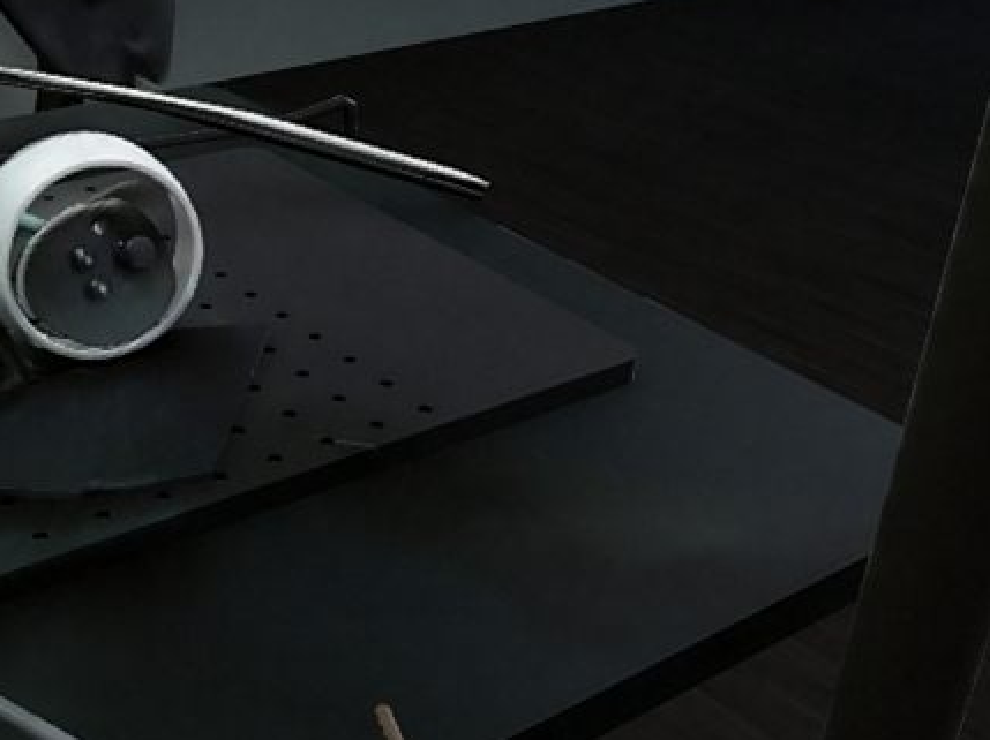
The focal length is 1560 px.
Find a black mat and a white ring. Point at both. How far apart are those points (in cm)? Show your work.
Black mat: pixel (174, 390), depth ≈ 63.9 cm
White ring: pixel (77, 280), depth ≈ 64.3 cm
Gap in the image plane ≈ 6.1 cm
Depth gap = 64.3 − 63.9 = 0.4 cm
Total distance = √(gap in the image plane² + depth gap²) = √(6.1² + 0.4²) = 6.1 cm
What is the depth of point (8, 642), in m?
0.516
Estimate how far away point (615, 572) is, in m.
0.567
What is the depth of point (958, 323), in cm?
34.9
